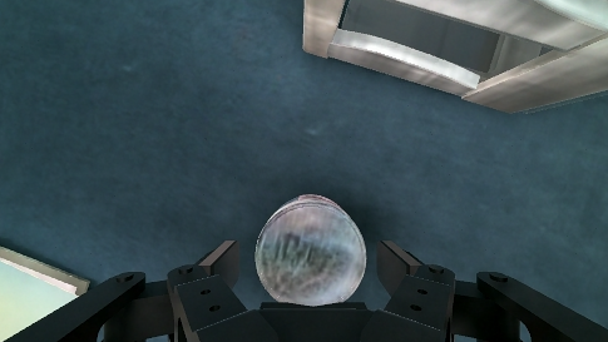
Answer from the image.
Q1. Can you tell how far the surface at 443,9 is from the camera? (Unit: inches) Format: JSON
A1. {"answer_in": 3.6}

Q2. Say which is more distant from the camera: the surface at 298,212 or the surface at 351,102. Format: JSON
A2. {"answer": "surface at 351,102"}

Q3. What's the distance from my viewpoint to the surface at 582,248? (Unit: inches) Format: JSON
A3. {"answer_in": 6.2}

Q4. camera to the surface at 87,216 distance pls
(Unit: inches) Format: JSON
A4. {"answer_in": 6.3}

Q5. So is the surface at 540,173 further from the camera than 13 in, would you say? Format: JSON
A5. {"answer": false}

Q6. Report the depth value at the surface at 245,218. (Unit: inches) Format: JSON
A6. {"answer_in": 6.2}

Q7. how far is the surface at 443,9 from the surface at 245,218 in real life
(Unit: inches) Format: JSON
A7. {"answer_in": 6.0}

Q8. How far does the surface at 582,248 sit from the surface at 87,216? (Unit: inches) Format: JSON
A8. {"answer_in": 13.6}

